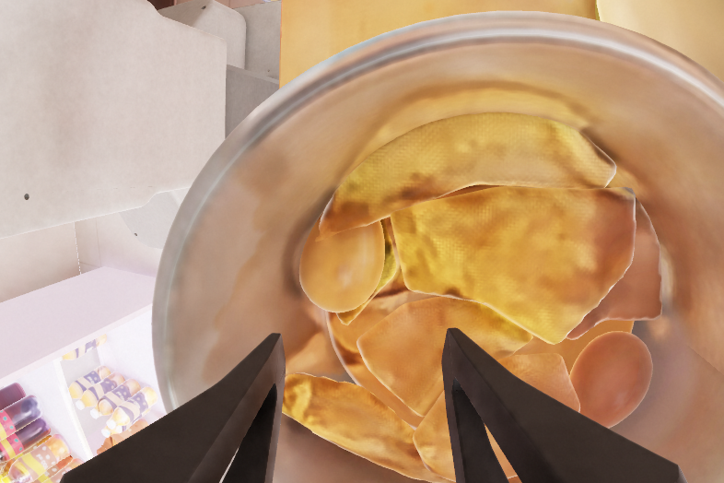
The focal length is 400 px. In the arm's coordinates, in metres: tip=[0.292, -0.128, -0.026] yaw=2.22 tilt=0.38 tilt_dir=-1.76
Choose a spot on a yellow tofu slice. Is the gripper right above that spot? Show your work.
Yellow tofu slice: at (540, 248)
Where the gripper would land: (402, 275)
Gap right in the image ~ 0.055 m
Gap up in the image ~ 0.022 m
Image right, in the arm's axes = (cos(yaw), sin(yaw)) = (cos(2.22), sin(2.22)) = (-0.605, 0.797)
Image up, in the arm's axes = (-sin(yaw), cos(yaw)) = (-0.797, -0.605)
Move = gap right * image right + gap up * image up = 0.055 * (-0.605, 0.797) + 0.022 * (-0.797, -0.605) = (-0.051, 0.031) m
New position = tip + move = (0.292, -0.128) + (-0.051, 0.031) = (0.241, -0.097) m
Distance to move = sqrt((-0.051)**2 + 0.031**2) = 0.060 m
Lined up (within 0.02 m)? 0.060 >= 0.02, so no
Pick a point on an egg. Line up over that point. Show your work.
Egg: at (354, 268)
Where the gripper would land: (402, 275)
Gap right in the image ~ -0.016 m
Gap up in the image ~ 0.009 m
Image right, in the arm's axes = (cos(yaw), sin(yaw)) = (cos(2.22), sin(2.22)) = (-0.605, 0.797)
Image up, in the arm's axes = (-sin(yaw), cos(yaw)) = (-0.797, -0.605)
Move = gap right * image right + gap up * image up = -0.016 * (-0.605, 0.797) + 0.009 * (-0.797, -0.605) = (0.003, -0.018) m
New position = tip + move = (0.292, -0.128) + (0.003, -0.018) = (0.295, -0.146) m
Distance to move = sqrt(0.003**2 + (-0.018)**2) = 0.018 m
Lined up before moving (within 0.02 m)? 0.018 < 0.02, so yes
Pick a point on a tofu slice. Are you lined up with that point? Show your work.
Tofu slice: at (539, 151)
Where the gripper would land: (402, 275)
Gap right in the image ~ 0.052 m
Gap up in the image ~ 0.057 m
Image right, in the arm's axes = (cos(yaw), sin(yaw)) = (cos(2.22), sin(2.22)) = (-0.605, 0.797)
Image up, in the arm's axes = (-sin(yaw), cos(yaw)) = (-0.797, -0.605)
Move = gap right * image right + gap up * image up = 0.052 * (-0.605, 0.797) + 0.057 * (-0.797, -0.605) = (-0.077, 0.007) m
New position = tip + move = (0.292, -0.128) + (-0.077, 0.007) = (0.215, -0.121) m
Distance to move = sqrt((-0.077)**2 + 0.007**2) = 0.077 m
Lined up (within 0.02 m)? 0.077 >= 0.02, so no
